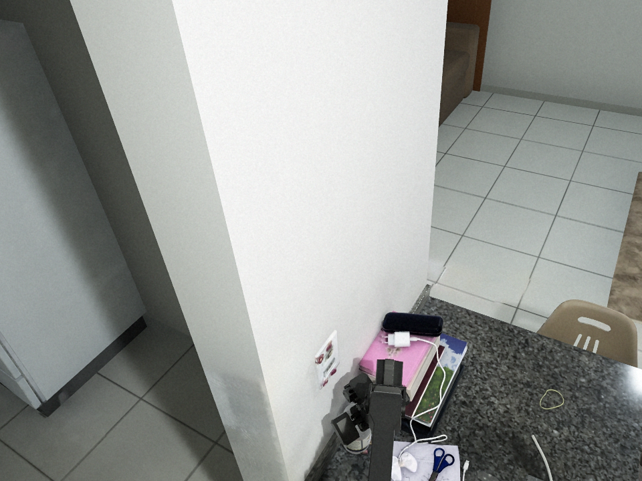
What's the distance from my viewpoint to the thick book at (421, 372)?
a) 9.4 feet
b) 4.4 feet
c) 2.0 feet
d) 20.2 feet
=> b
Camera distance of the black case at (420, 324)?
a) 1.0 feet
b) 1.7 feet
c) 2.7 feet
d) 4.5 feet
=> d
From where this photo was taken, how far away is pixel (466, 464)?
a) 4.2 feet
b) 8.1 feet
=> a
